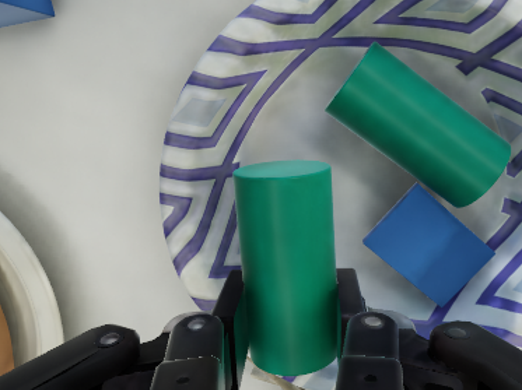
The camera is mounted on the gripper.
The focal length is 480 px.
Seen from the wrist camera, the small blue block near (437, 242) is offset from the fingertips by 5 cm right.
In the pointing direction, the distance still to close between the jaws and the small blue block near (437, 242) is 2 cm.
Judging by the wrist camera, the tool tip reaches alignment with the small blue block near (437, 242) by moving up.
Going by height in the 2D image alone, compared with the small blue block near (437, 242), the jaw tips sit lower.
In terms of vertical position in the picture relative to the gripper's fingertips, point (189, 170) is further up.
